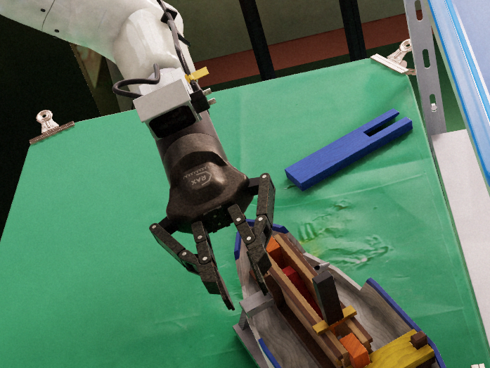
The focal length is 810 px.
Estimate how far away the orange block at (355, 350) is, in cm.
69.4
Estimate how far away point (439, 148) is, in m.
1.236
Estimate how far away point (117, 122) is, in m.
1.279
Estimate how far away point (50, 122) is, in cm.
131.0
